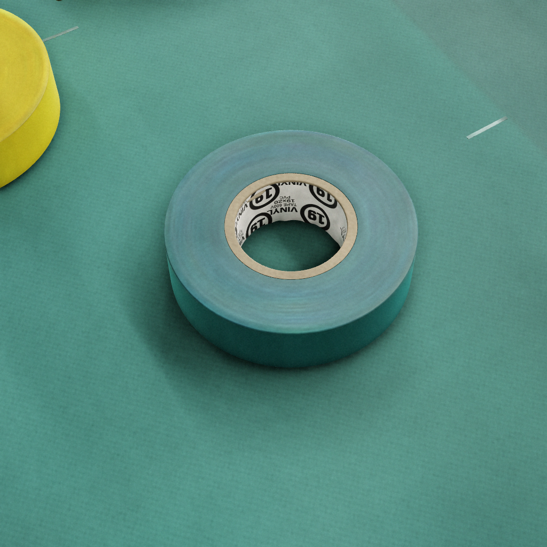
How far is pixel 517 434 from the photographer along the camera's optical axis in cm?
26.6

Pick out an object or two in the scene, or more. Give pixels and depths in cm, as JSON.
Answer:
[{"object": "teal tape roll", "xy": [286, 332], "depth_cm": 26.1}]

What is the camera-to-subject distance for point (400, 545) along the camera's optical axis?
24.9 centimetres

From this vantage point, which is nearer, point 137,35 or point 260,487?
point 260,487

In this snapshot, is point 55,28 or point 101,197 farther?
point 55,28

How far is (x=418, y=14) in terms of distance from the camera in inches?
15.25

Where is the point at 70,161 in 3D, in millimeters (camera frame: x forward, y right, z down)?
(322, -66, -37)

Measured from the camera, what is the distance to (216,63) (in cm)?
34.6

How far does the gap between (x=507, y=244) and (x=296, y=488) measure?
102 mm

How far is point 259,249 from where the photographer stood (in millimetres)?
301

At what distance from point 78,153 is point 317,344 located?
11.1 centimetres

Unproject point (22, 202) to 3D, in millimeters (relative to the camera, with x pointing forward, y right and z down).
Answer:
(312, -79, -22)

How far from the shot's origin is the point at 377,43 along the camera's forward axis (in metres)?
0.352

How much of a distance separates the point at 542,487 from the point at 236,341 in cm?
9.0

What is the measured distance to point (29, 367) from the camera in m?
0.279

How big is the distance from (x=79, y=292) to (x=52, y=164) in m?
0.052

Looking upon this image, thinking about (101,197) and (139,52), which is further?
(139,52)

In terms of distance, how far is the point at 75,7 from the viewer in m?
0.364
